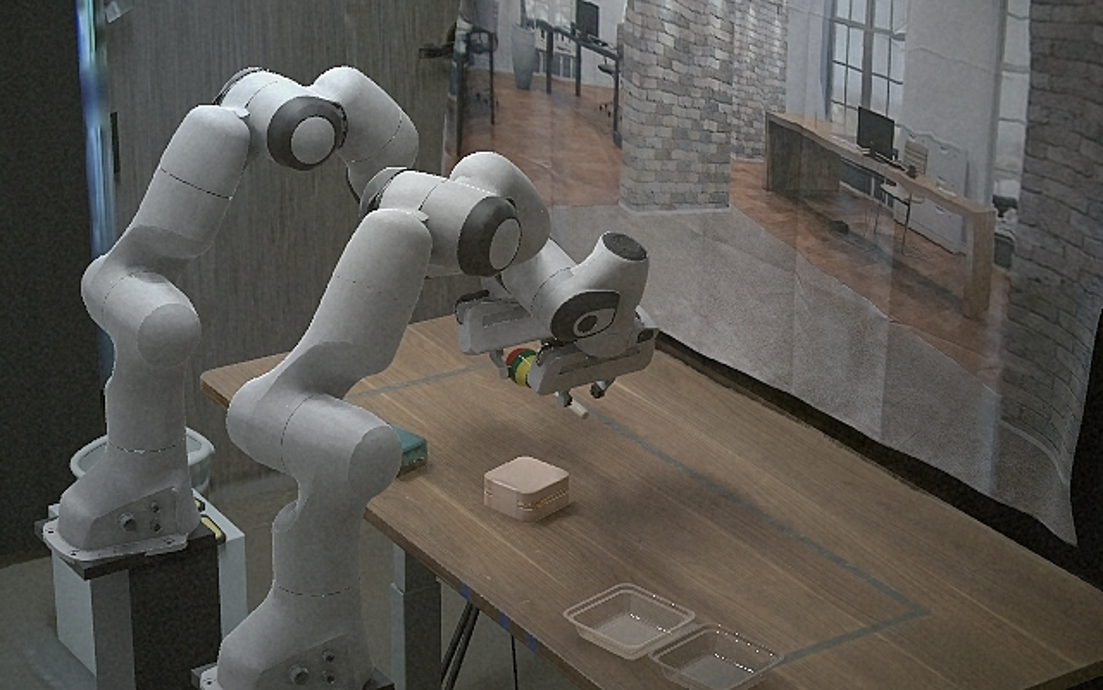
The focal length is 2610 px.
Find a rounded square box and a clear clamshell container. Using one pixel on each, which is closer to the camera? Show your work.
Rounded square box: pixel (528, 478), depth ≈ 380.7 cm
Clear clamshell container: pixel (693, 664), depth ≈ 341.2 cm
Comparison: 341.2 < 380.7
Closer: clear clamshell container
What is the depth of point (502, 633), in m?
5.25
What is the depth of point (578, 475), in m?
3.94
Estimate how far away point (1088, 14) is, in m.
3.37
